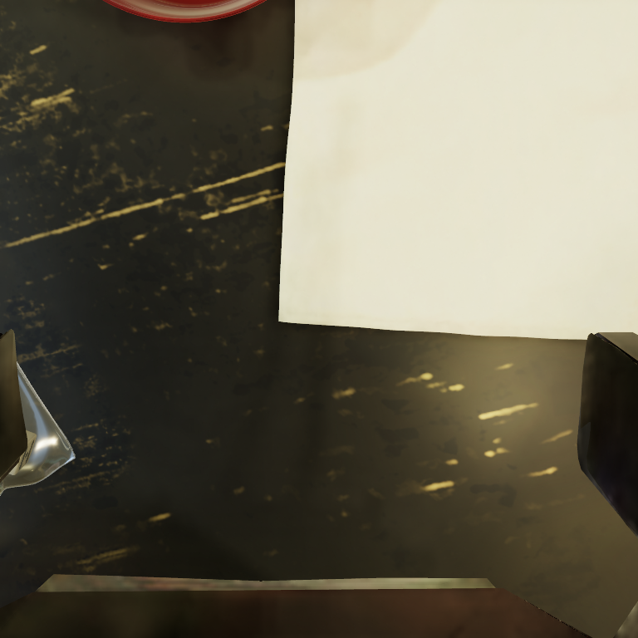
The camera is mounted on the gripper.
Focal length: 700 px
Tell me the distance from the viewpoint to the point at (487, 188). Report lengths in m.
0.310 m
The point at (107, 21) — depth in m?
0.296 m
From this vantage point, how far off is the point at (405, 208) in m?
0.311 m
In this picture, how far from the camera is the point at (458, 228) in m?
0.313 m
What distance separates the point at (487, 188) from the point at (458, 228) in m?
0.021 m
